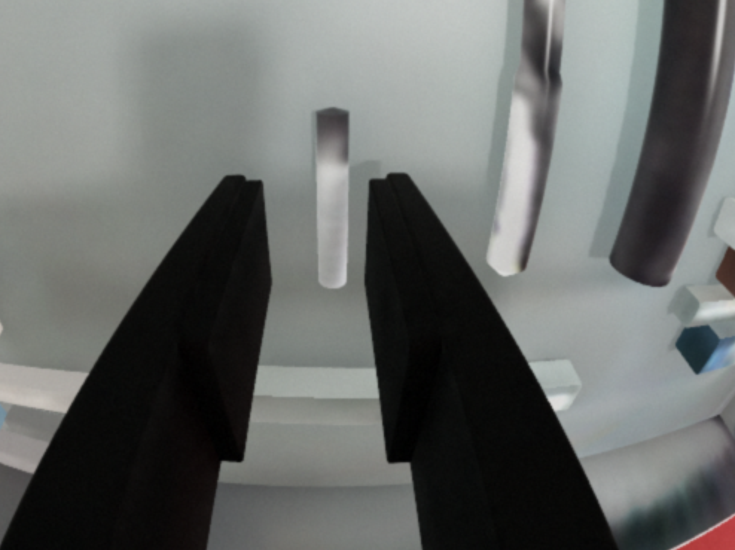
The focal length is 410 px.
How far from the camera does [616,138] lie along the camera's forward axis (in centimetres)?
8.3

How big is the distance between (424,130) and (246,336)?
0.178 feet

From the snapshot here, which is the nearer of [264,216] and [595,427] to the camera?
[264,216]

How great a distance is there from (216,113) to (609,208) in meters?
0.097

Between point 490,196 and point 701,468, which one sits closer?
point 490,196

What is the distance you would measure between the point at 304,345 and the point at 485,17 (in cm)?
9.2

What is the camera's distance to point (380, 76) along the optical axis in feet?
0.238

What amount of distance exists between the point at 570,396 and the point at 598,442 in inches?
3.28

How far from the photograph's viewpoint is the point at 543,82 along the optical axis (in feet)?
0.214

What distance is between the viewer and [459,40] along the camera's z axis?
6.9 centimetres

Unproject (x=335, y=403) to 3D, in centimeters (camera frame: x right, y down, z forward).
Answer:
(-0.8, 3.5, 10.6)

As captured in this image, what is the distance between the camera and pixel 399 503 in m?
0.158

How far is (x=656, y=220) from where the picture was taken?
3.08 inches

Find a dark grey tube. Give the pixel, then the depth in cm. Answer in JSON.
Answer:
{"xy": [656, 208], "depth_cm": 7.7}

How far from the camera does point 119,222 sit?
0.084 metres

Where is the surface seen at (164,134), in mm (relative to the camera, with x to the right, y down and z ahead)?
(-42, -29, 74)

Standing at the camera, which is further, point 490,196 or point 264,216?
point 490,196

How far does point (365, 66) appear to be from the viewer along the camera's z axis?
2.79 inches
